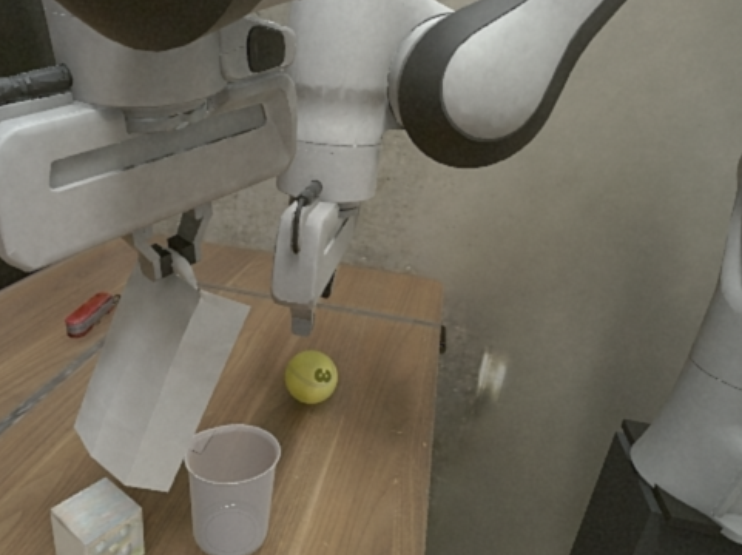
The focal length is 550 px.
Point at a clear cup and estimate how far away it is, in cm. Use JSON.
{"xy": [229, 469], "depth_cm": 51.9}
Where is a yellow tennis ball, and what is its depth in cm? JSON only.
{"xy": [304, 384], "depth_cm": 66.8}
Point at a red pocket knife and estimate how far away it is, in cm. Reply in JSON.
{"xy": [87, 312], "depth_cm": 83.2}
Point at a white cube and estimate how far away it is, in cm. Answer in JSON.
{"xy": [85, 540], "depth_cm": 42.6}
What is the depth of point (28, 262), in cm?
27.9
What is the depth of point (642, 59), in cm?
91.4
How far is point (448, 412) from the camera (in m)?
1.232
